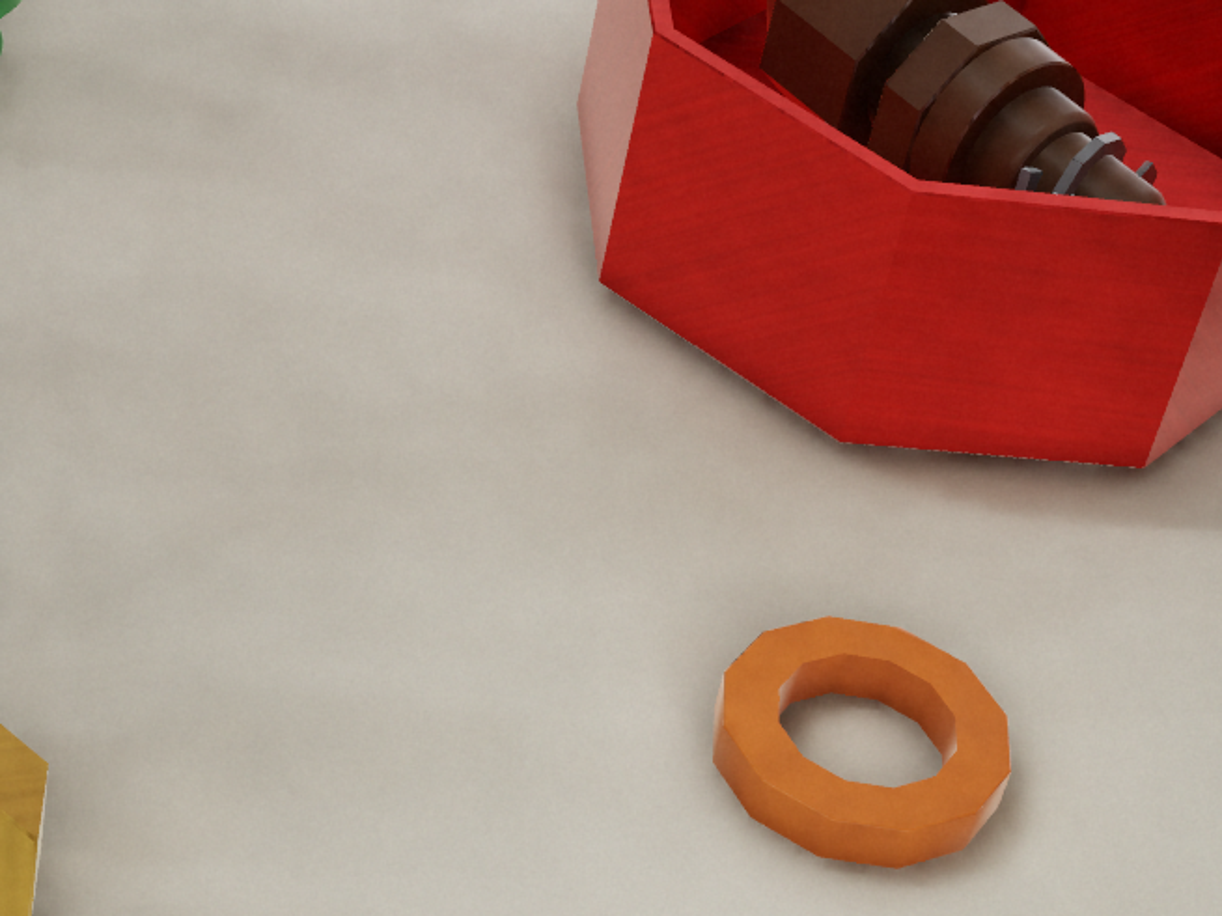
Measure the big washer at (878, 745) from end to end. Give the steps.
Actual span ≈ 3.2 cm
Endpoints: (714, 719), (1010, 766)
Span in the image = √((1010 − 714)² + (766 − 719)²) = 300 px
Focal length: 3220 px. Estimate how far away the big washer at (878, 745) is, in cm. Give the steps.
Distance = focal length × actual span ÷ span in the image = 3220 × 3.2 ÷ 300 = 34.3 cm
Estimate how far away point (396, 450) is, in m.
0.37
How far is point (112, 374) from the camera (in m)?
0.37
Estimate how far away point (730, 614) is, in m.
0.36
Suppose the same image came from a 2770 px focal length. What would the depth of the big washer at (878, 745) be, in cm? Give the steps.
Distance = focal length × actual span ÷ span in the image = 2770 × 3.2 ÷ 300 = 29.5 cm
